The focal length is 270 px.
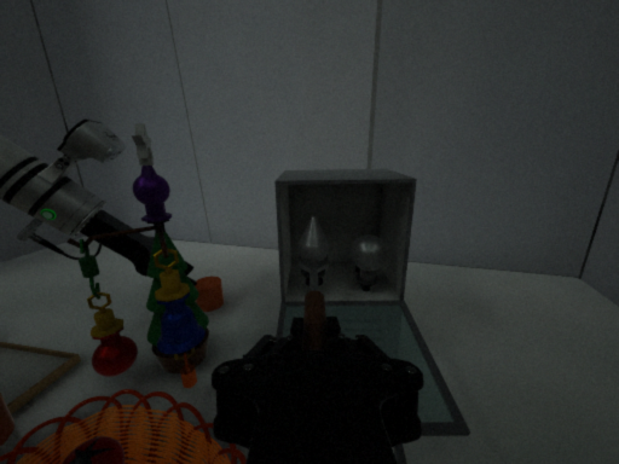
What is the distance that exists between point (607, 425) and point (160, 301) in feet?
1.358

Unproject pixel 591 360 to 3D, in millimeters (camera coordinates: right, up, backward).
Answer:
(332, -151, -317)

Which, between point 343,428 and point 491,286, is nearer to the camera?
point 343,428

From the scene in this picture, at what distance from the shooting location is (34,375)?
30.2 cm

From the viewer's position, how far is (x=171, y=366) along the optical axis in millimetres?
299

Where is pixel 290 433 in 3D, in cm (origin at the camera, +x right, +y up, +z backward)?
(-0.6, -6.2, -8.3)

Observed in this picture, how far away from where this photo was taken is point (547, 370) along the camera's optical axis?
12.01 inches

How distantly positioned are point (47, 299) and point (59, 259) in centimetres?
21.7

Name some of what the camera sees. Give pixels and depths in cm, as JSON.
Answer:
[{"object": "grey teardrop ornament", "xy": [311, 237], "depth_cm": 27.0}, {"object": "grey ball ornament", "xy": [375, 255], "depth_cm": 28.0}, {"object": "orange basket", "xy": [132, 447], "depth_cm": 22.1}]

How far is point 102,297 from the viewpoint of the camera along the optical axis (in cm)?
46.5

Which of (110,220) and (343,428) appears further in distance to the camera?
(110,220)

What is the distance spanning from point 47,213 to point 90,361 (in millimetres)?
182

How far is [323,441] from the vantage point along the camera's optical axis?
80 millimetres

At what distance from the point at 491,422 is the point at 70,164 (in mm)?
513

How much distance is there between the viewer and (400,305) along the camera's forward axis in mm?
283

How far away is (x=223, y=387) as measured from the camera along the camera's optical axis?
0.107 metres

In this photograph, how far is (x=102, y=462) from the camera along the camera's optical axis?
0.611ft

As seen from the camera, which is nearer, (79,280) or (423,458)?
(423,458)
